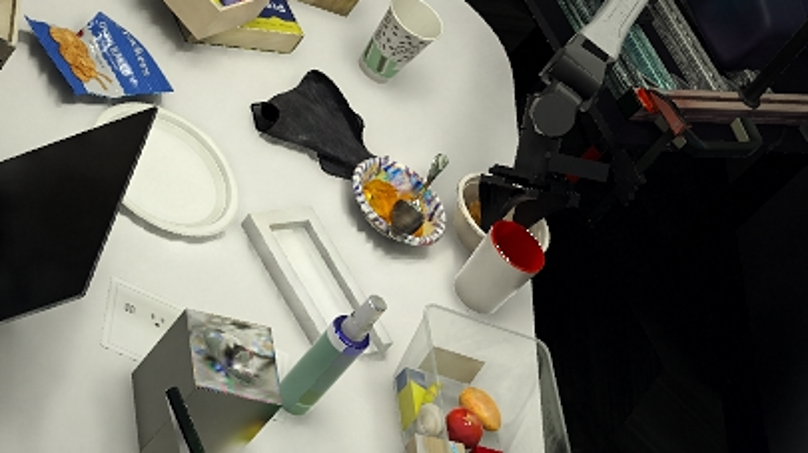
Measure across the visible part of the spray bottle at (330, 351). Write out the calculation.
Real size ≈ 5.1 cm
Edge pixels: (317, 339), (348, 368)
Apparent size = √((348 − 317)² + (368 − 339)²) = 42 px
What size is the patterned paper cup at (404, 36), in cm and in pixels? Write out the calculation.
Real size ≈ 13.5 cm
Edge pixels: (378, 83), (424, 3)
Apparent size = √((424 − 378)² + (83 − 3)²) = 92 px
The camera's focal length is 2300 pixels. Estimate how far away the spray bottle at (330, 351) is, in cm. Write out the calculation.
Depth = focal length × real size ÷ apparent size = 2300 × 5.1 ÷ 42 = 279.3 cm
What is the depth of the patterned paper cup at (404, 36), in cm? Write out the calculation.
Depth = focal length × real size ÷ apparent size = 2300 × 13.5 ÷ 92 = 337.5 cm
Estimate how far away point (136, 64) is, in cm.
300.3
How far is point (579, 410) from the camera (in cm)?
443.5
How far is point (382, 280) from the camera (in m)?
3.06
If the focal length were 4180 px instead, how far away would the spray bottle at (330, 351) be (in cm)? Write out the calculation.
Depth = focal length × real size ÷ apparent size = 4180 × 5.1 ÷ 42 = 507.6 cm
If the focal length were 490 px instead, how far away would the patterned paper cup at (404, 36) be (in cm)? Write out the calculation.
Depth = focal length × real size ÷ apparent size = 490 × 13.5 ÷ 92 = 71.9 cm
